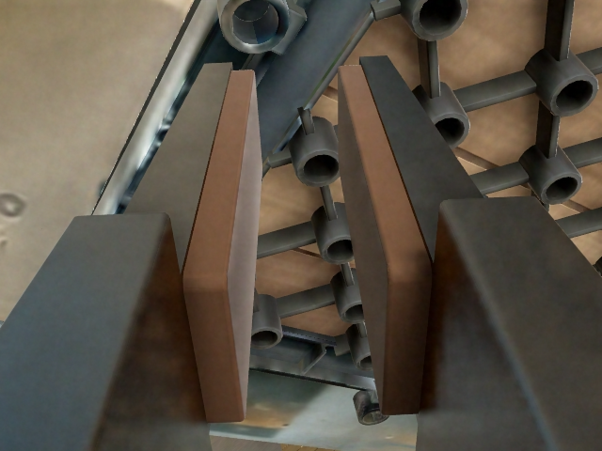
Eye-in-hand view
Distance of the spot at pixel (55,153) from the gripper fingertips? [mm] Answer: 89
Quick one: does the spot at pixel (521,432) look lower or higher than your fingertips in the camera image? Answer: lower
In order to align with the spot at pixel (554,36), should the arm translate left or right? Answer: right
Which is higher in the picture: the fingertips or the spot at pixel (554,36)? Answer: the spot at pixel (554,36)
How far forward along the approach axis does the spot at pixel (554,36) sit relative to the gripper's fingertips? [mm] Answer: 53
